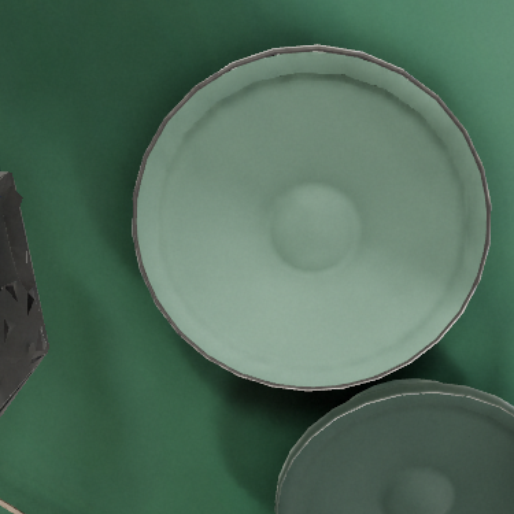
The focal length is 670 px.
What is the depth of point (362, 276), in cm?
10.2
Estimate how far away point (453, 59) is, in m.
0.10
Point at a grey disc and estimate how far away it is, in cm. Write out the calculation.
Position in the image: (254, 222)
Opposite edges: (178, 104), (445, 332)
Span in pixels = sqrt((445 - 178)^2 + (332 - 104)^2) = 351 px
Real span ≈ 5.1 cm
Distance = focal length * real span / span in pixels = 670 * 5.1 / 351 = 9.7 cm
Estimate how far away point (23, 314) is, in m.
0.09
